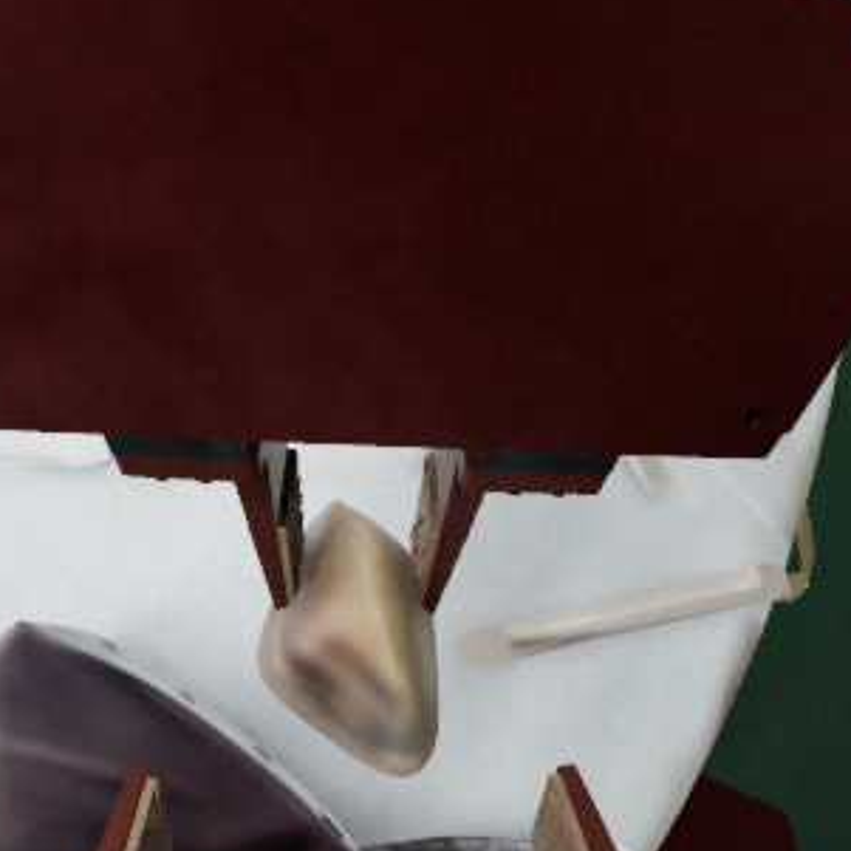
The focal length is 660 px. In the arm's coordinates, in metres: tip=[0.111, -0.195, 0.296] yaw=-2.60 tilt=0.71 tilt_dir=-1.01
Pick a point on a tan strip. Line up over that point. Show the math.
Tan strip: at (569, 623)
Spot straight below the gripper: (348, 746)
Offset right in the image ≈ 0.123 m
Offset up in the image ≈ 0.061 m
Image right, in the arm's axes = (cos(yaw), sin(yaw)) = (cos(-2.60), sin(-2.60)) = (-0.857, -0.516)
Image up, in the arm's axes = (-sin(yaw), cos(yaw)) = (0.516, -0.857)
Move = offset right × image right + offset up × image up = 0.123 × (-0.857, -0.516) + 0.061 × (0.516, -0.857) = (-0.074, -0.116) m
New position = tip + move = (0.111, -0.195) + (-0.074, -0.116) = (0.037, -0.311) m
Distance to move = √((-0.074)² + (-0.116)²) = 0.138 m
Lined up to begin with (within 0.02 m)? 0.138 ≥ 0.02, so no
